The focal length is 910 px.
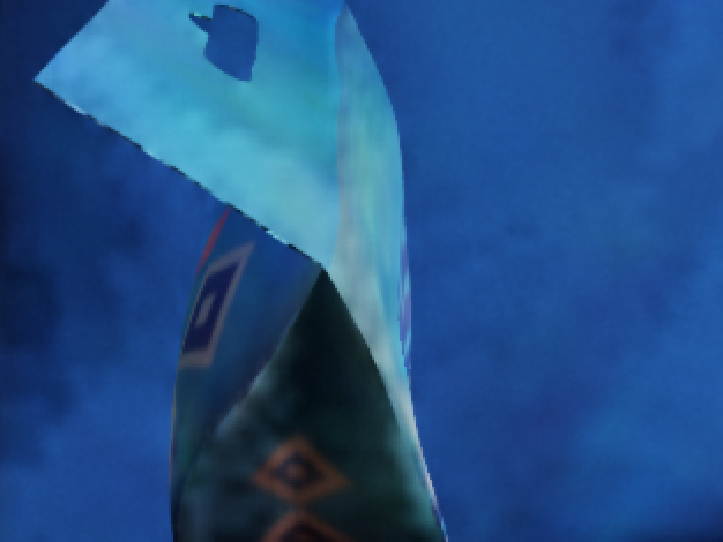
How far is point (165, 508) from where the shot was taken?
27.8 centimetres

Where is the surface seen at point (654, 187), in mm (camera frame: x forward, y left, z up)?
(213, -68, 19)

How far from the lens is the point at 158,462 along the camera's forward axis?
0.26 metres

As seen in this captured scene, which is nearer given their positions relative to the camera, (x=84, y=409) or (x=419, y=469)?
(x=419, y=469)

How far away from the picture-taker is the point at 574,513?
0.926 ft

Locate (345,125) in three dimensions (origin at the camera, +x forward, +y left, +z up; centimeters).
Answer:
(10.9, 0.2, 1.7)

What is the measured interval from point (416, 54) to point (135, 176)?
0.228 ft

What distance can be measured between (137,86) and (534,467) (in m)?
0.21

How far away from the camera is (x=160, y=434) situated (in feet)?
0.85

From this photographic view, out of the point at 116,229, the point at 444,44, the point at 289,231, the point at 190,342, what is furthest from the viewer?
the point at 116,229

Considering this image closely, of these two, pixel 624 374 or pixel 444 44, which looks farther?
pixel 624 374

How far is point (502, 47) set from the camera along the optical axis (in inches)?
7.58

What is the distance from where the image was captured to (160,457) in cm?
26.3

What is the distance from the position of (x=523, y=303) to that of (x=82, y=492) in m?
0.14

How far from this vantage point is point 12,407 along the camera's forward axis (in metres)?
0.25

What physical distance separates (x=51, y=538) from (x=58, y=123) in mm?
148

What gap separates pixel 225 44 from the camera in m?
0.19

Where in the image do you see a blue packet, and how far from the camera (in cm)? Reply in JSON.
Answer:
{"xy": [296, 531], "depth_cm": 11.1}
